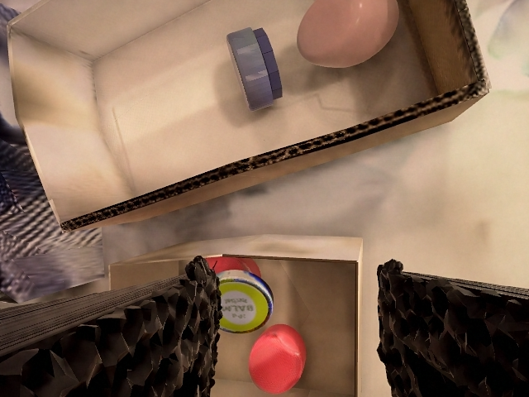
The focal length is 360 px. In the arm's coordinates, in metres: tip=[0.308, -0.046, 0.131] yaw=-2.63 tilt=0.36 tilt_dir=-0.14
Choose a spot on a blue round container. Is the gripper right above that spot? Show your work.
Blue round container: pixel (250, 75)
Spot straight below the gripper: (340, 232)
Offset right in the picture ≈ -0.036 m
Offset up in the picture ≈ 0.074 m
Picture right, in the arm's axes = (cos(yaw), sin(yaw)) = (cos(-2.63), sin(-2.63)) = (-0.872, -0.490)
Picture up, in the arm's axes = (-sin(yaw), cos(yaw)) = (0.490, -0.872)
Move = offset right × picture right + offset up × picture up = -0.036 × (-0.872, -0.490) + 0.074 × (0.490, -0.872) = (0.068, -0.047) m
Goal = tip + move = (0.308, -0.046) + (0.068, -0.047) = (0.376, -0.093) m
Distance to move = √(0.068² + (-0.047)²) = 0.083 m
Lined up (within 0.02 m)? 0.083 ≥ 0.02, so no
